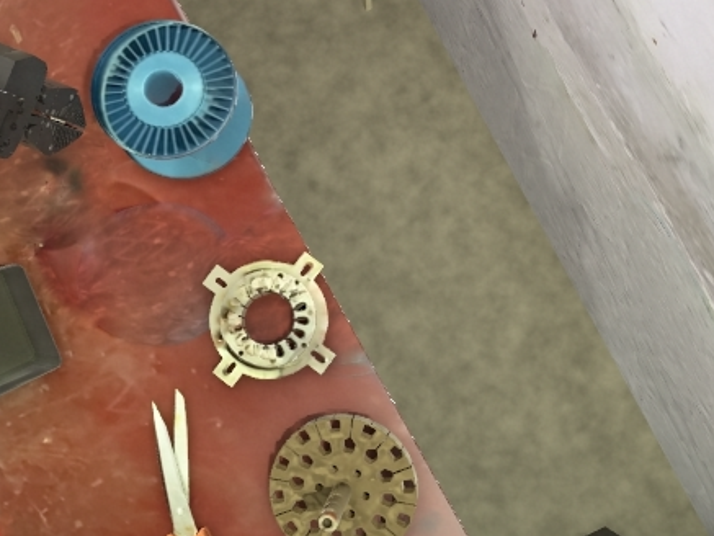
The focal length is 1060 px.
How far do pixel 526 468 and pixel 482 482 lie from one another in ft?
0.243

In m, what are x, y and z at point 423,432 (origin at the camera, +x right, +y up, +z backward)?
(0.107, -0.263, -1.733)

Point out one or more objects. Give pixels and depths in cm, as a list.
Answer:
- blue plastic spool (209, 95): 95.0 cm
- brown slotted disc (337, 509): 90.0 cm
- orange handled scissors (169, 469): 99.8 cm
- cream stator core (254, 357): 99.3 cm

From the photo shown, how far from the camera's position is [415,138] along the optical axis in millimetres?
1789

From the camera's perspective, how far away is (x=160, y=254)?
1031 millimetres

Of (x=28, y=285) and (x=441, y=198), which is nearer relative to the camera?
(x=28, y=285)

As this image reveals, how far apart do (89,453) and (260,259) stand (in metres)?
0.245

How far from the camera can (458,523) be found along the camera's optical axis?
0.992 meters

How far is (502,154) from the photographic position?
178.0 cm

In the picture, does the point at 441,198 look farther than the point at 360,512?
Yes

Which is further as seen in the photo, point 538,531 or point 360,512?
point 538,531

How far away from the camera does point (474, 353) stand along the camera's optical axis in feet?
5.722

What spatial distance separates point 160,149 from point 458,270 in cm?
89.0

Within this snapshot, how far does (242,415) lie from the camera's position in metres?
1.011

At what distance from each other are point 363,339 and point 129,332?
76.7cm

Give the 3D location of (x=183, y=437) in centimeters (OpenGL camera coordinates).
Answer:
(-16.2, -15.8, -100.4)

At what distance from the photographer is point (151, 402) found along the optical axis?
101.5 centimetres

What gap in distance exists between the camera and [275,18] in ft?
5.979
